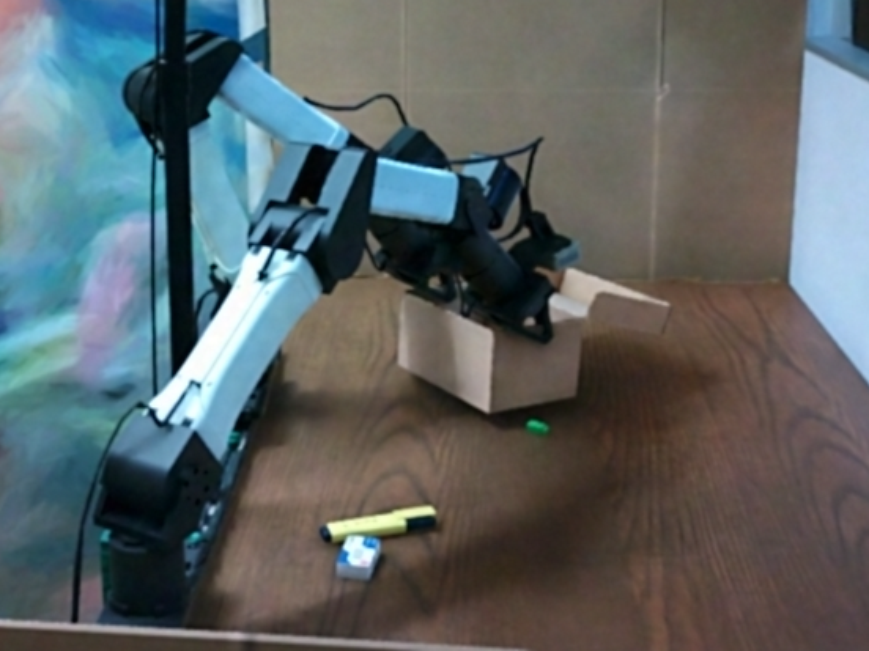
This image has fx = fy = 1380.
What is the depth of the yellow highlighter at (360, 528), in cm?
136.4
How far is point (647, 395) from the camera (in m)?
1.687
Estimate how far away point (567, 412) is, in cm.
163.9
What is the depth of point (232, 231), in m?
1.569
